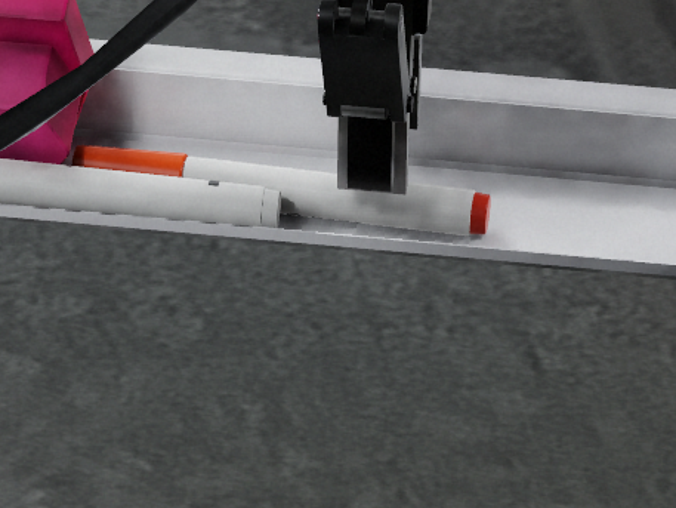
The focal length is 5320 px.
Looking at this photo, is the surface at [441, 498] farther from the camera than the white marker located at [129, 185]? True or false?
true

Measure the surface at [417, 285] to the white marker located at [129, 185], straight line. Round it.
About 1.5m.

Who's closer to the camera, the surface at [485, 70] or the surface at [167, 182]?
It's the surface at [167, 182].

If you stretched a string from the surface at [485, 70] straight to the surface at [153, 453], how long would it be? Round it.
About 0.6m, straight-line.

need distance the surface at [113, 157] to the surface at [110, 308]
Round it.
They're about 1.5m apart.

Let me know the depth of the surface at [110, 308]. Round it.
3.2m from the camera.

